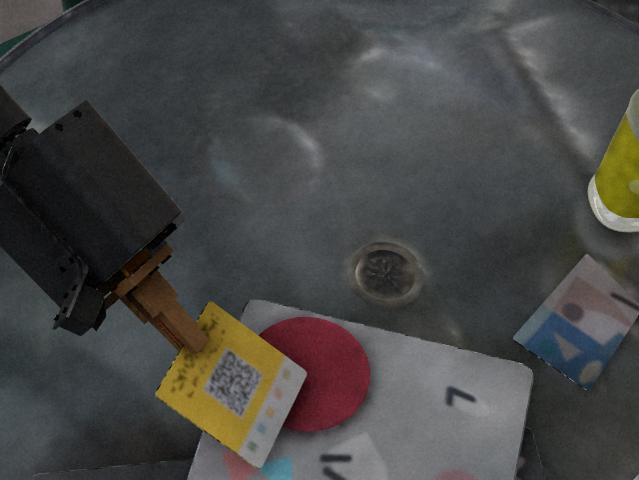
the yellow qr code card at (236,404) further than 50 inches from cam
Answer:
no
In terms of distance to the camera, which is greater: the spot at pixel (324,364) or the spot at pixel (103,193)?
Answer:
the spot at pixel (324,364)
How far back from the lens is the spot at pixel (312,460)? Answer in inches.
Answer:
27.7 inches
How far apart are the spot at pixel (103,193) and the yellow qr code card at (236,404) in real space, point to point? Answer in inches.
Answer:
6.6 inches
What's the range from the camera to the spot at pixel (486,351)? Answer in inches.
Answer:
32.2 inches
For this image, determine the depth of the spot at pixel (144,438). Answer in inches.
Answer:
29.6 inches
